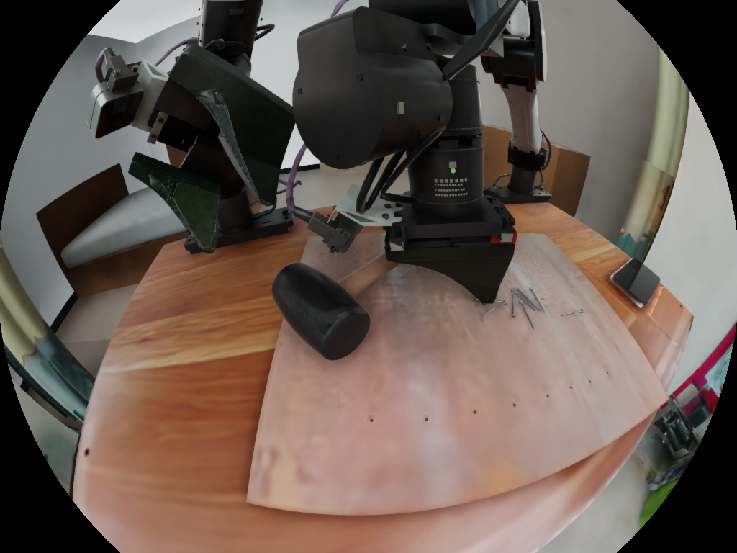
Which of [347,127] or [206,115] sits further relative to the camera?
[206,115]

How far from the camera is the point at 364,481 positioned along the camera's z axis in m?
0.122

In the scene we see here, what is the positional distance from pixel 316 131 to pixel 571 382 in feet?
0.849

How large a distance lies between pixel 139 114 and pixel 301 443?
28.7 centimetres

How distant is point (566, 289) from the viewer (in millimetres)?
251

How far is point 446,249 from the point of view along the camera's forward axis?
0.181 metres

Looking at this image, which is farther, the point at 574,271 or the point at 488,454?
the point at 574,271

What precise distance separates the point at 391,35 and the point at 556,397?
0.835 feet

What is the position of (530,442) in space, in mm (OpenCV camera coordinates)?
(114, 117, 128)

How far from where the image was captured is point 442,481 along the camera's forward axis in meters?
0.118

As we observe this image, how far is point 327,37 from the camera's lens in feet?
0.221

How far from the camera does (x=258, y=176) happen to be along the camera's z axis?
14.2cm

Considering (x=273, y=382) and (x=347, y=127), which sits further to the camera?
(x=273, y=382)

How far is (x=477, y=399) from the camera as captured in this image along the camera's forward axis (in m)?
0.162

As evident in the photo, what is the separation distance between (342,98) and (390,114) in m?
0.021

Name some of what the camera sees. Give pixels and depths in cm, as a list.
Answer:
- black phone [638,283]: 24.7 cm
- rubber mallet [322,325]: 16.8 cm

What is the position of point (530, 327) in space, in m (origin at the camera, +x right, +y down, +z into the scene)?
(0.158, 0.050, 0.211)

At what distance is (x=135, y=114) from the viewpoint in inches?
4.66
